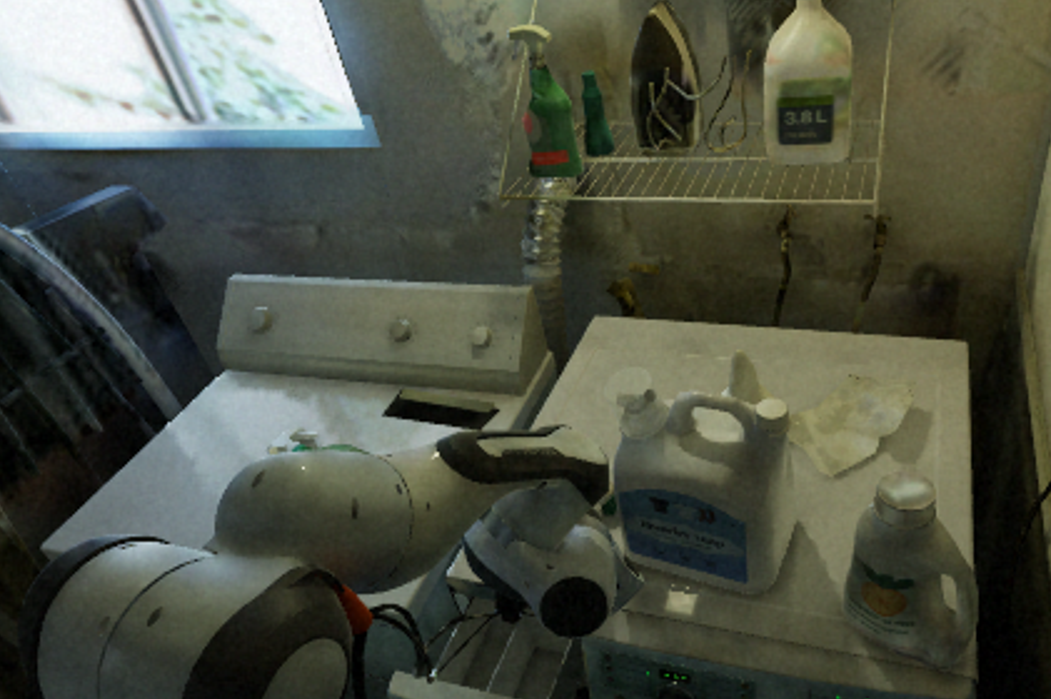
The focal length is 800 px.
Input: Determine whether the dark green bottle at (x=600, y=146) or the large white detergent jug at (x=695, y=478) is closer to the camera.
Output: large white detergent jug
Input: Need the closer of the green bottle at (x=555, y=128) and the white detergent bottle at (x=897, y=595) to the camera.
Output: white detergent bottle
Input: How wide should I open the fingers to get around the large white detergent jug at (x=695, y=478)? Use feet.
Output: 0.8
